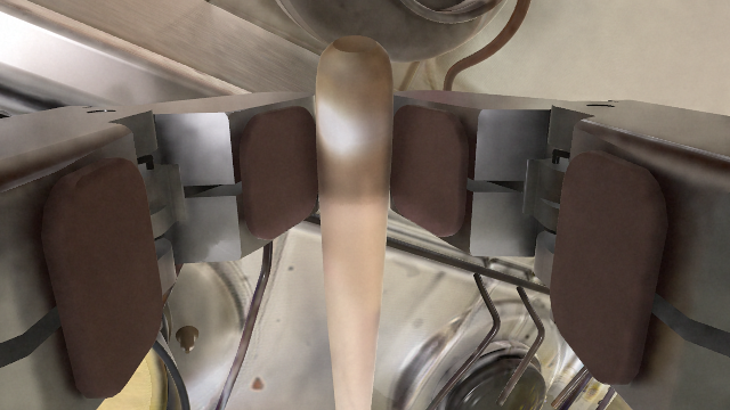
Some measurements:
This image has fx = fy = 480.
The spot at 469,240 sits 10.9 cm from the camera.
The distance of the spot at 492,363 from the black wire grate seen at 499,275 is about 6.2 cm.
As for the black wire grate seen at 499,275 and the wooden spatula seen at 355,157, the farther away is the black wire grate.
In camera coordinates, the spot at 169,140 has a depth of 9.8 cm.
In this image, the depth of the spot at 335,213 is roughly 13.2 cm.
